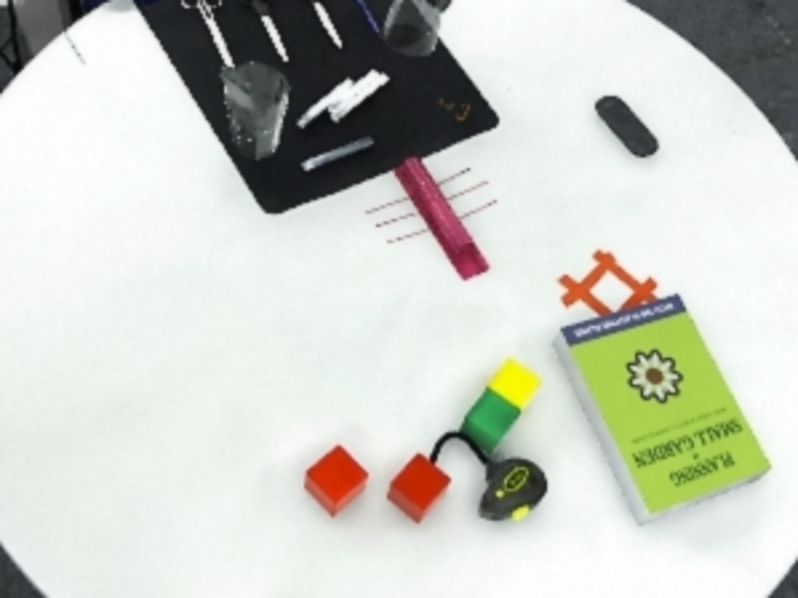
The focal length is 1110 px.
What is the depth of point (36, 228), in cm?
135.1
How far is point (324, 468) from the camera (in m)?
1.219
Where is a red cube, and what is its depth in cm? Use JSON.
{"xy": [420, 473], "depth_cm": 124.1}
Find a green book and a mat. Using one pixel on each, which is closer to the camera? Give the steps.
Green book: at (655, 423), depth ≈ 135.0 cm
Mat: at (415, 97), depth ≈ 159.7 cm
Depths: 135.0 < 159.7
Closer to the camera: green book
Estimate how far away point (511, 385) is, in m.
1.327
